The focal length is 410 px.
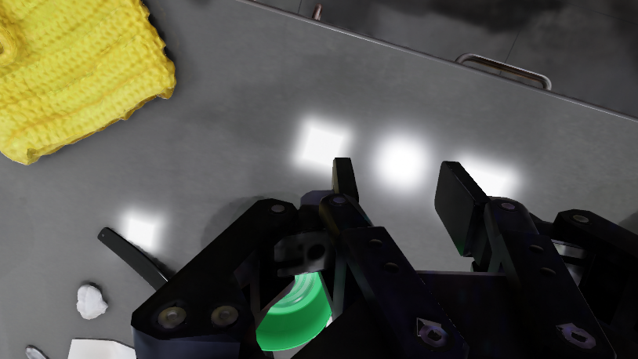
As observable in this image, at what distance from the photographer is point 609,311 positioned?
11.9cm

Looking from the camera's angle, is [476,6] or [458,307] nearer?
[458,307]

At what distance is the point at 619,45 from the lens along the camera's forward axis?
1168 mm

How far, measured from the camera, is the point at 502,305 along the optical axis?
0.297 ft

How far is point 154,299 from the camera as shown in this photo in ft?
0.271

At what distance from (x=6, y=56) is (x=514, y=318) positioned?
0.373m

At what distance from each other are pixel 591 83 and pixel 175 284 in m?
1.414

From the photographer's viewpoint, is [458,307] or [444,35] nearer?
[458,307]

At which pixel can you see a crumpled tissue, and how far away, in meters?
(87, 295), 0.412 meters

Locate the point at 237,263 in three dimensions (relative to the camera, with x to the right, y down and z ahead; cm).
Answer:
(-1.9, 2.0, 9.5)

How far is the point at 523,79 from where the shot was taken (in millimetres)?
1211

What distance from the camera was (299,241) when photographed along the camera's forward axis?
4.70 inches

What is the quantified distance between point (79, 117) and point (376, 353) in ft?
1.126

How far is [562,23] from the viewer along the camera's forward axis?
115.2cm

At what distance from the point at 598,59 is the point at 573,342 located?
1.384 metres

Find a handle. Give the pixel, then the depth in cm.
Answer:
(547, 84), 42.5 cm

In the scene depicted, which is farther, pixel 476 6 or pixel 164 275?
pixel 476 6

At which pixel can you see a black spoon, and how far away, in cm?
[113,241], 39.6 cm

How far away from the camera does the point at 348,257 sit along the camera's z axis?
0.323ft

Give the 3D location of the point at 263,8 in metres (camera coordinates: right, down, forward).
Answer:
(-0.043, -0.133, 0.315)
